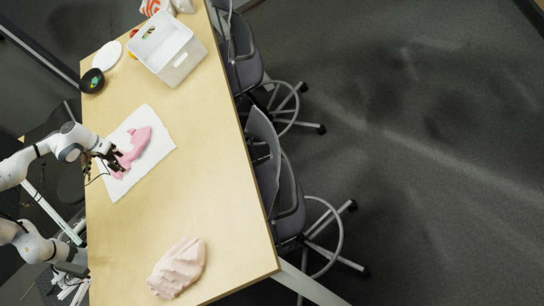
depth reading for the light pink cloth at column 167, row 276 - 2.04m
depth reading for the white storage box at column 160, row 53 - 2.85m
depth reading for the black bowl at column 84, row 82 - 2.99m
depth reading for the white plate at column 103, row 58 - 3.09m
